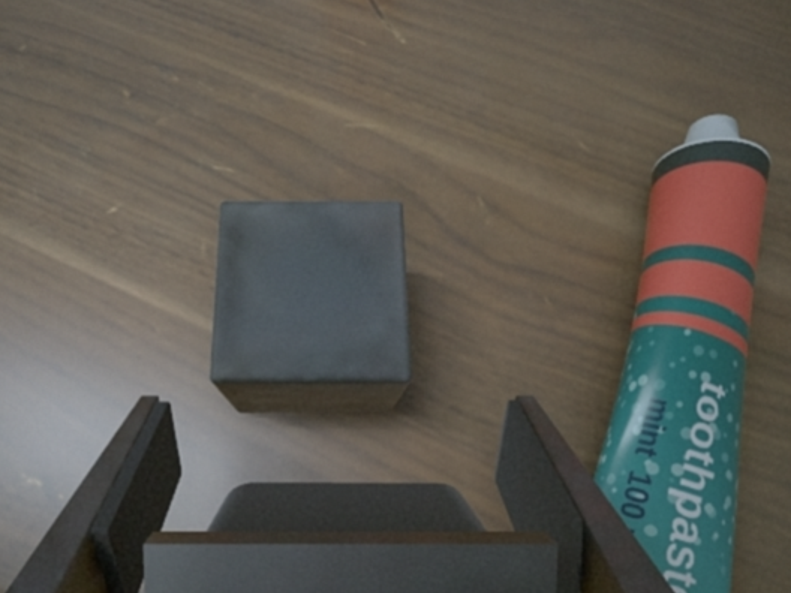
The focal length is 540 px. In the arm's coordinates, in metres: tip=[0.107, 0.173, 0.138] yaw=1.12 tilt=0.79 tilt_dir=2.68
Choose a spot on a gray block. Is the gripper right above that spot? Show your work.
Gray block: pixel (273, 310)
Spot straight below the gripper: (334, 458)
Offset right in the image ~ -0.017 m
Offset up in the image ~ 0.036 m
Image right, in the arm's axes = (cos(yaw), sin(yaw)) = (cos(1.12), sin(1.12)) = (0.436, 0.900)
Image up, in the arm's axes = (-sin(yaw), cos(yaw)) = (-0.900, 0.436)
Move = offset right * image right + offset up * image up = -0.017 * (0.436, 0.900) + 0.036 * (-0.900, 0.436) = (-0.040, 0.000) m
Goal = tip + move = (0.107, 0.173) + (-0.040, 0.000) = (0.067, 0.173) m
Length of the move = sqrt((-0.040)**2 + 0.000**2) = 0.040 m
Lined up (within 0.02 m)? 0.040 >= 0.02, so no
